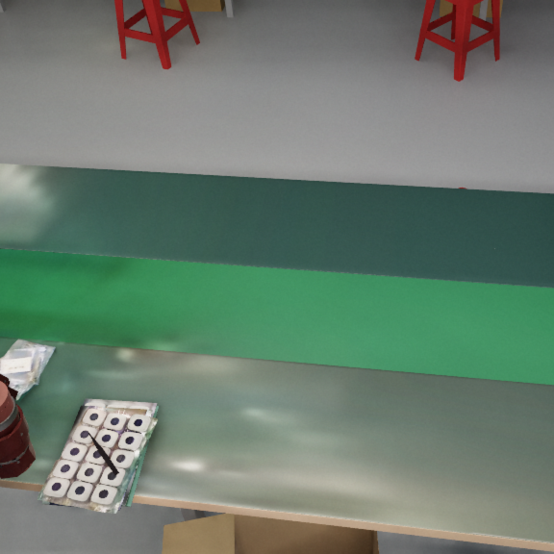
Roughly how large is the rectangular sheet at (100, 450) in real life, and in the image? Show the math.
True size ≈ 21.9 cm
Edge pixels: (77, 506), (119, 407)
Size in pixels = √((119 - 77)² + (506 - 407)²) = 108 px
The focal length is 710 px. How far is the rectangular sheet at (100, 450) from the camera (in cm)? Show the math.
Depth = focal length · true size / size in pixels = 710 · 21.9 / 108 = 144.0 cm
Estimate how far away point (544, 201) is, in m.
1.935
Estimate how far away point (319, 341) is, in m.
1.646
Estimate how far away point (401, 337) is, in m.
1.644
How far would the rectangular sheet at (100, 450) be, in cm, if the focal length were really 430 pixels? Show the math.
Depth = focal length · true size / size in pixels = 430 · 21.9 / 108 = 87.2 cm
